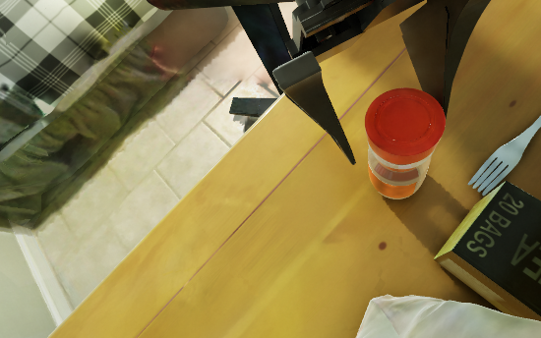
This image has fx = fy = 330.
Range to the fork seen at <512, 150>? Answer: The fork seen at <512, 150> sits about 0.3 m away.
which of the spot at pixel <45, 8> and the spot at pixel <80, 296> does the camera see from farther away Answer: The spot at pixel <80, 296> is further.
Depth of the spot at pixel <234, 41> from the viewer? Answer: Roughly 1.6 m from the viewpoint.
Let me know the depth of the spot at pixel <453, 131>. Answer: Approximately 0.3 m.
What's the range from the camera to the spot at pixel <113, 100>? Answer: Roughly 1.6 m from the viewpoint.
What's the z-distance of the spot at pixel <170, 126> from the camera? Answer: 1.6 m or so.
